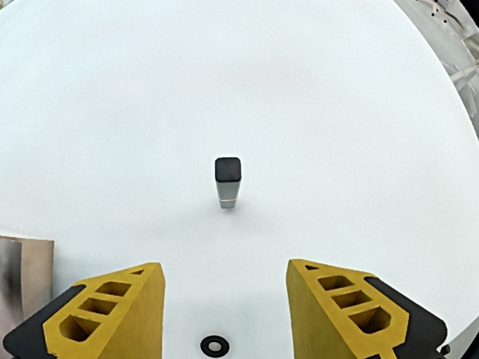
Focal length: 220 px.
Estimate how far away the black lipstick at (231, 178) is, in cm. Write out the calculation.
True size ~ 1.4 cm
Opposite edges: (215, 178), (241, 178)
Size in the image = 241 - 215 = 26 px
Depth = focal length * true size / size in the image = 220 * 1.4 / 26 = 11.8 cm
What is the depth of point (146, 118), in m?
0.242
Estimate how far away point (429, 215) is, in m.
0.211
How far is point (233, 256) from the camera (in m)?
0.199
